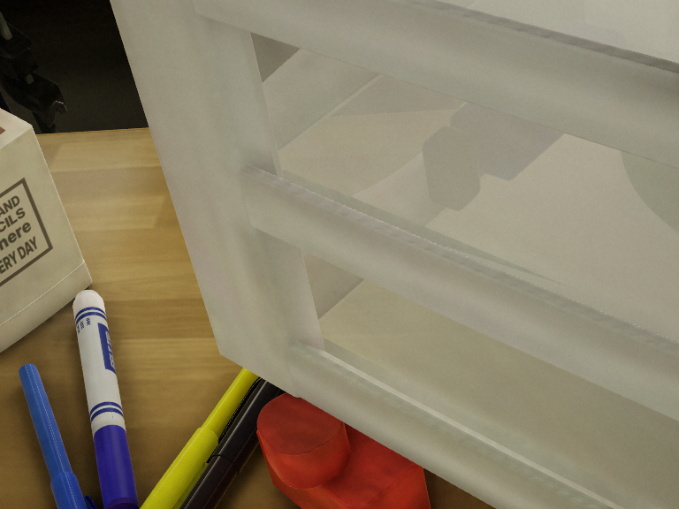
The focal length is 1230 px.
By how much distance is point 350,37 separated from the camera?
0.31 m

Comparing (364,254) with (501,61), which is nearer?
(501,61)

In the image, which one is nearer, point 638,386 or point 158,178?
point 638,386

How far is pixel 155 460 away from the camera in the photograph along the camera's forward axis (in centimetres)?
51.1

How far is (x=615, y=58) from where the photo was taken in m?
0.26

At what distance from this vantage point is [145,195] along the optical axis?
656mm

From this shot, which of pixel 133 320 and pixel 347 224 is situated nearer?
pixel 347 224

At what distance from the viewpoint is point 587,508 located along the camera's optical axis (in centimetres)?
36.1

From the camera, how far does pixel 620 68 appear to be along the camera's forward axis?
255 mm

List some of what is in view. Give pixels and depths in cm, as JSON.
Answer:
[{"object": "yellow marker", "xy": [230, 397], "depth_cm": 51.7}, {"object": "black marker", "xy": [206, 490], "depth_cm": 47.8}, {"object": "blue marker", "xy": [46, 415], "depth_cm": 52.7}]

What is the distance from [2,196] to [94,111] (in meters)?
1.69

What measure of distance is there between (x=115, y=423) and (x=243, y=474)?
0.06 metres

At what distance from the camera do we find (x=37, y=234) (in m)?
0.57

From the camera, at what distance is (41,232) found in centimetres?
56.9

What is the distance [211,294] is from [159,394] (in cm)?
10.6

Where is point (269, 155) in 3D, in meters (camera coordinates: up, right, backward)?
(0.032, -0.022, -0.392)

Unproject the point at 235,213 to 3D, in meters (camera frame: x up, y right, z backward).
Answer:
(0.013, -0.034, -0.402)

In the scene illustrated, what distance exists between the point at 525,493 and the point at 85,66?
206.9 cm
